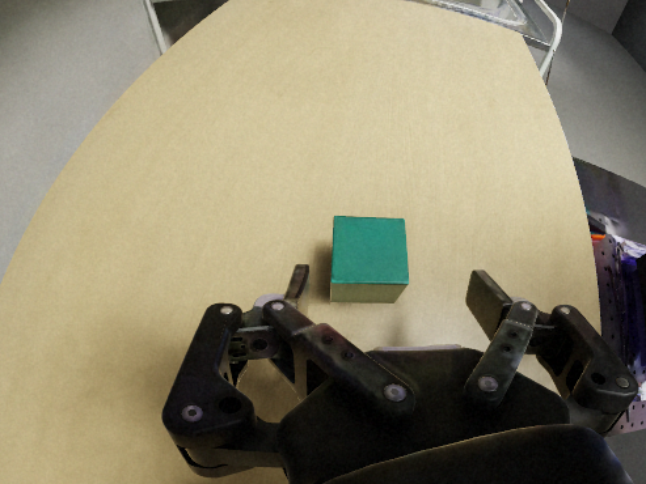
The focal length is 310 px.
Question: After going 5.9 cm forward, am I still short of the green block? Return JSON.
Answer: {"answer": false}

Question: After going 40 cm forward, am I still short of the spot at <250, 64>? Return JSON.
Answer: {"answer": false}

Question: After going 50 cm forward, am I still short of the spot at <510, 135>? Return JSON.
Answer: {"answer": false}

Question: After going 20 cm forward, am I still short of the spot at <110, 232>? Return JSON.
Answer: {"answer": false}

